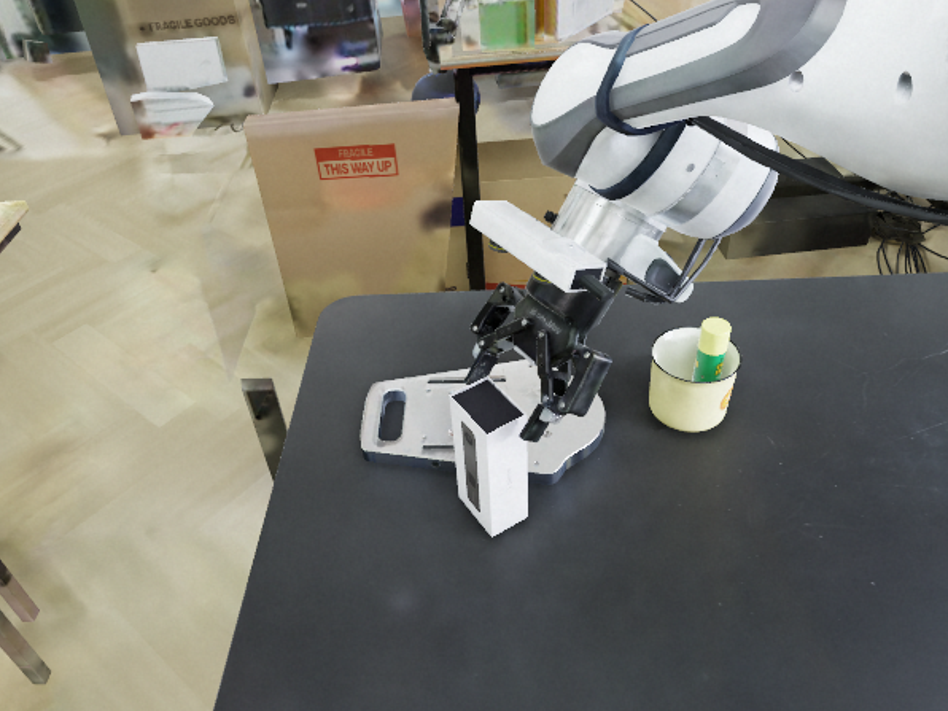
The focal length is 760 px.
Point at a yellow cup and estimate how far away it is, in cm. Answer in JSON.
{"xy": [686, 412], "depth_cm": 83.8}
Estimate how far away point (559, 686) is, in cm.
65.7
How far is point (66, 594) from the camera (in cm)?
163.7
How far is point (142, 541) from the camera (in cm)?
172.6
